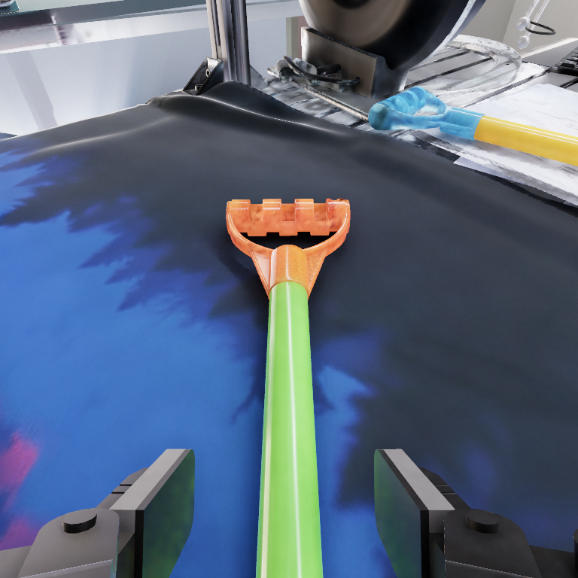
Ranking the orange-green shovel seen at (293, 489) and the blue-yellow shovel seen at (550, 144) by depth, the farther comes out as the blue-yellow shovel.
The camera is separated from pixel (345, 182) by 307mm.
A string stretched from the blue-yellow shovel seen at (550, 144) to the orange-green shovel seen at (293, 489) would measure 313mm.
